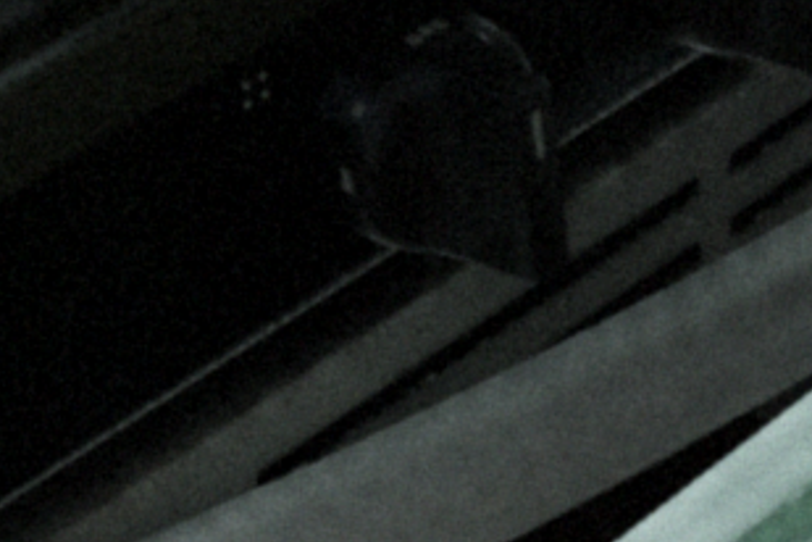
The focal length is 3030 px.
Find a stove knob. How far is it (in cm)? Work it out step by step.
Position in the image: (437, 156)
Opposite edges: (320, 97), (559, 160)
Apparent size = √((559 - 320)² + (160 - 97)²) = 247 px
Actual size ≈ 5.0 cm
Depth = focal length × actual size / apparent size = 3030 × 5.0 / 247 = 61.3 cm
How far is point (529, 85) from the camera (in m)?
0.60
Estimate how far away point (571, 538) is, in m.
0.75
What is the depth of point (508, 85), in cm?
59.9
